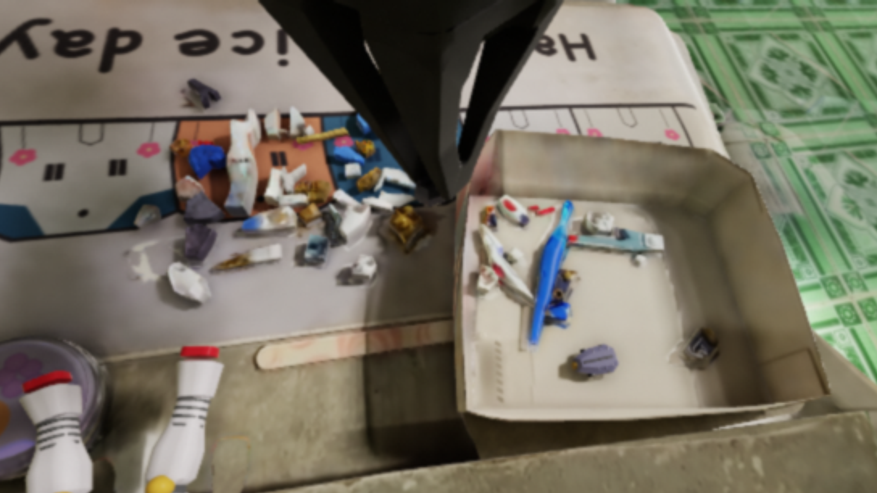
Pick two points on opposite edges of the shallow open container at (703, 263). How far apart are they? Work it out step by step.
Real size ≈ 21.4 cm
Edges: (455, 274), (793, 274)
Apparent size = 793 − 455 = 338 px
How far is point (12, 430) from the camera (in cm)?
19.2
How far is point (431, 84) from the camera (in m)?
0.089
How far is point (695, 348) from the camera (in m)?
0.266
